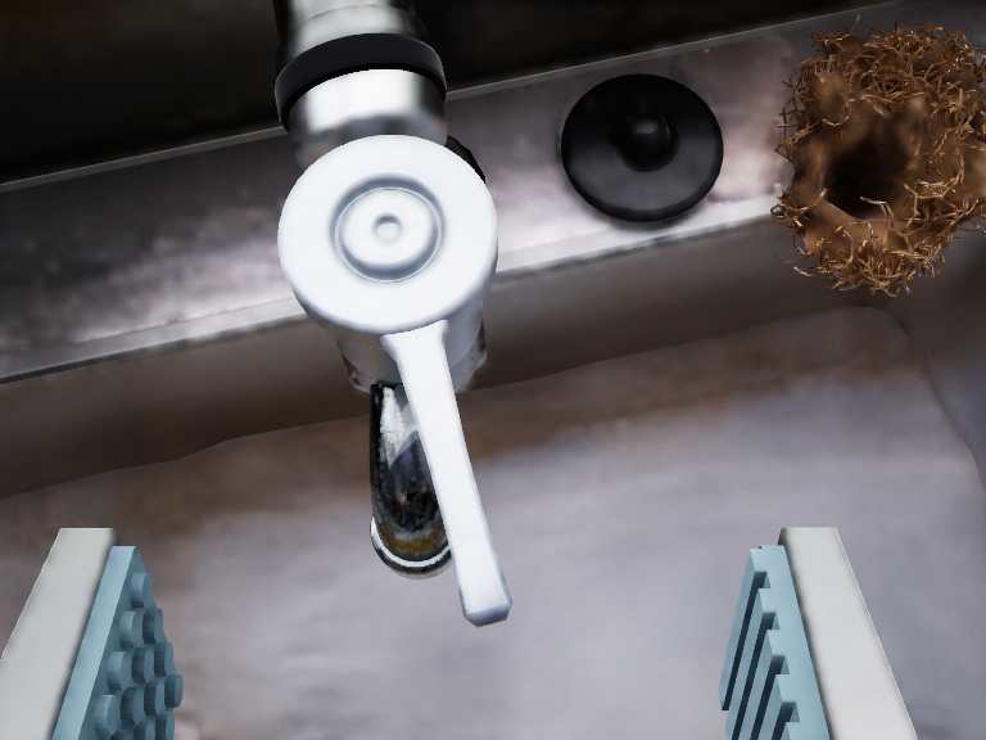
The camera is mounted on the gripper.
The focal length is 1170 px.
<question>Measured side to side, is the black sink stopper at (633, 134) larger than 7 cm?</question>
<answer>no</answer>
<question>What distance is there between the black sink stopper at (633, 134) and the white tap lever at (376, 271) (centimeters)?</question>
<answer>Looks like 19.3 cm.</answer>
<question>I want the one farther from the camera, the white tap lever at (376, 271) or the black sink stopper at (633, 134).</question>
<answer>I'd go with the black sink stopper.</answer>
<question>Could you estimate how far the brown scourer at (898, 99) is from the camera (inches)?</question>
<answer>Its depth is about 12.7 in.</answer>
